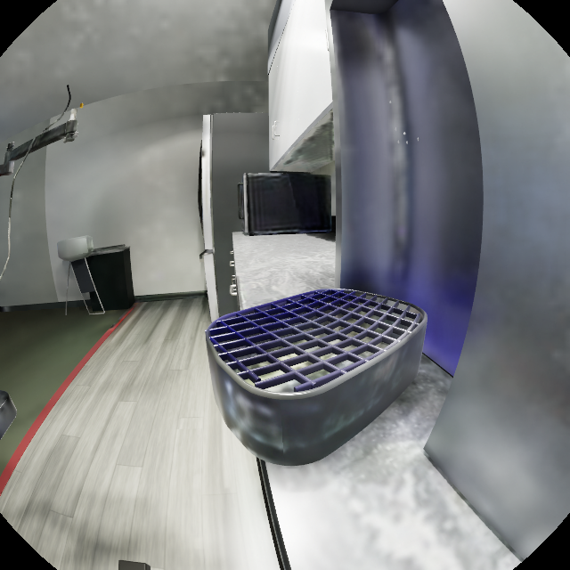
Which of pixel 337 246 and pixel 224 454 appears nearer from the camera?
pixel 337 246

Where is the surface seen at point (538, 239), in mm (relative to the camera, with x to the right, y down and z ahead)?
(68, -12, 42)

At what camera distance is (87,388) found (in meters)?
1.150

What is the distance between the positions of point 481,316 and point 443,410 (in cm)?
4.4

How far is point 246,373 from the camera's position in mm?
95

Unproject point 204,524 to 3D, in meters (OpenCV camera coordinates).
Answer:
(-0.273, 0.809, 0.544)

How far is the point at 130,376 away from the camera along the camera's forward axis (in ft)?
4.427

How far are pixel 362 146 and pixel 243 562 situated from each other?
1.002 metres

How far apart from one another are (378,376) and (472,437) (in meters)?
0.052

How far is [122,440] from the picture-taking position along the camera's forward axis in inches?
33.47

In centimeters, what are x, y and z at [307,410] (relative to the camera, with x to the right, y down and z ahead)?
(0.8, 4.5, 8.3)

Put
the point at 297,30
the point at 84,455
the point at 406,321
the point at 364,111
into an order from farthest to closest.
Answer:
the point at 297,30
the point at 84,455
the point at 364,111
the point at 406,321

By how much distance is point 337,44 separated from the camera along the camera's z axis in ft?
0.485

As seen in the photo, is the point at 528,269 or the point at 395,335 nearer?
the point at 528,269

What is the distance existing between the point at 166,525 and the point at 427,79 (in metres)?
1.167

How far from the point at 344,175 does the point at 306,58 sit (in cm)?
97.4

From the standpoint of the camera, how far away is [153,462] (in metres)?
0.772

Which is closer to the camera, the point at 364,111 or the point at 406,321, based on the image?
the point at 406,321

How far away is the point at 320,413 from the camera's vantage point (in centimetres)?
8.5

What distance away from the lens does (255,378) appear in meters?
0.092

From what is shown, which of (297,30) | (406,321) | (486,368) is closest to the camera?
(486,368)

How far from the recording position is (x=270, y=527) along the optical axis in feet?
1.804

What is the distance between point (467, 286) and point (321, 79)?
84.6cm
